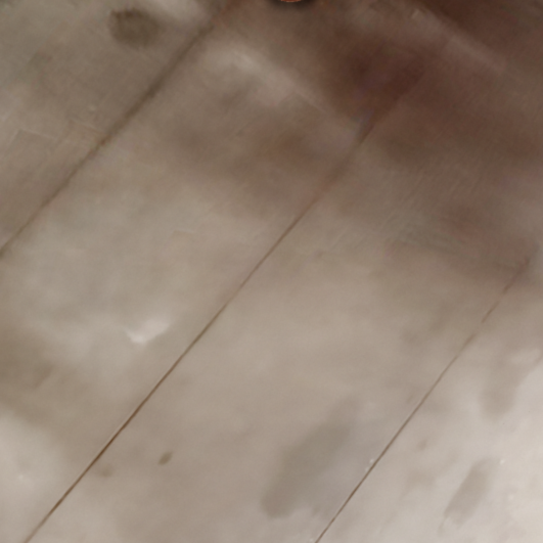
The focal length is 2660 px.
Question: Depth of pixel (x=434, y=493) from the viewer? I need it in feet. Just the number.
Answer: 7.5

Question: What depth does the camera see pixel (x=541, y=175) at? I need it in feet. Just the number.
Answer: 8.4

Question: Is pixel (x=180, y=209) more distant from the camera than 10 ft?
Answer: no

